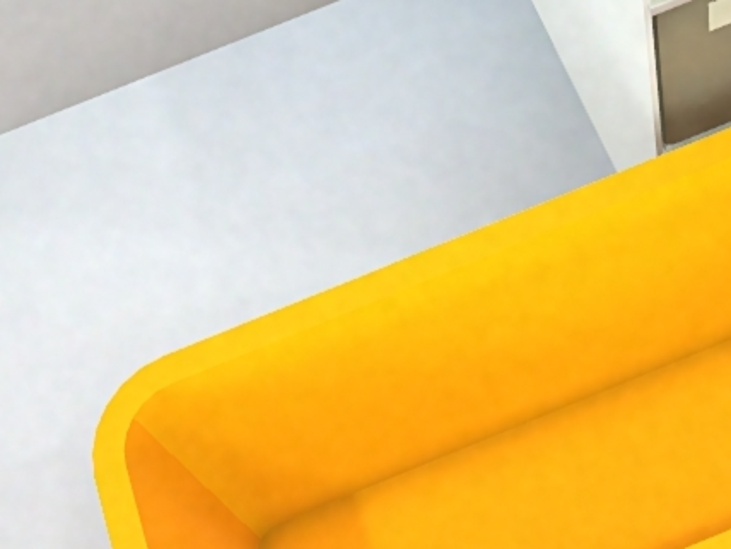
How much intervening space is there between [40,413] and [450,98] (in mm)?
191

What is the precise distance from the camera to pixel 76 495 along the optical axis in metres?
0.553

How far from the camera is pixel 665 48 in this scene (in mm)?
424

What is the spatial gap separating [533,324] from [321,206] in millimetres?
135

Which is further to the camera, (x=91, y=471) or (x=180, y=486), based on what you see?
(x=91, y=471)

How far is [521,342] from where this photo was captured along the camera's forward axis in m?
0.482

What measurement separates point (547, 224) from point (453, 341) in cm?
5.2

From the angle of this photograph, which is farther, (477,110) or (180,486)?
(477,110)

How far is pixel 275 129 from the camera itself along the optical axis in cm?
60.4

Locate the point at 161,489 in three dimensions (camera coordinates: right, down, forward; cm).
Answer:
(-5.8, 6.2, 45.4)

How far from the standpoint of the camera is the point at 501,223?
0.441m

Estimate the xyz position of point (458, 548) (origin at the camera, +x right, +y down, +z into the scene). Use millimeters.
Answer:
(31, 89, 511)

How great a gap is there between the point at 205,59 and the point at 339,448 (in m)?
0.198

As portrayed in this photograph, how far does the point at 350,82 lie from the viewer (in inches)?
23.88

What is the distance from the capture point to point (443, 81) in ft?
1.962

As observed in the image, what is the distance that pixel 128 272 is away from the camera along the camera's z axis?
23.19 inches
